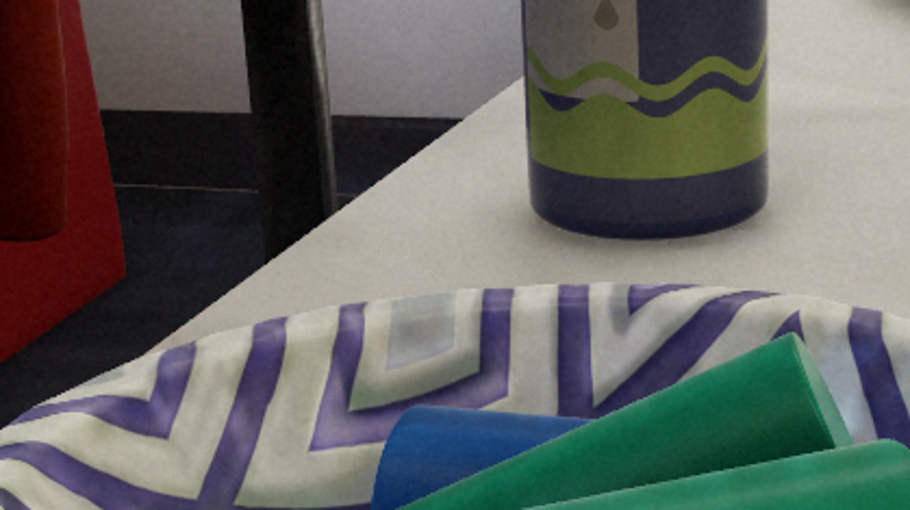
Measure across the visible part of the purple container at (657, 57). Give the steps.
Actual size ≈ 5.0 cm
Opposite edges: (523, 57), (768, 57)
Apparent size = 768 - 523 = 245 px
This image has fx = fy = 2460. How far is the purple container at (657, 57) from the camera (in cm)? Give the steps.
Depth = focal length × actual size / apparent size = 2460 × 5.0 / 245 = 50.2 cm
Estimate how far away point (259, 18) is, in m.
0.55
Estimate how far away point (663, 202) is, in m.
0.50
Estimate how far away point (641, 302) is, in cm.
35.4
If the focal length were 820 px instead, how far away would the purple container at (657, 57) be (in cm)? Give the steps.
Depth = focal length × actual size / apparent size = 820 × 5.0 / 245 = 16.7 cm
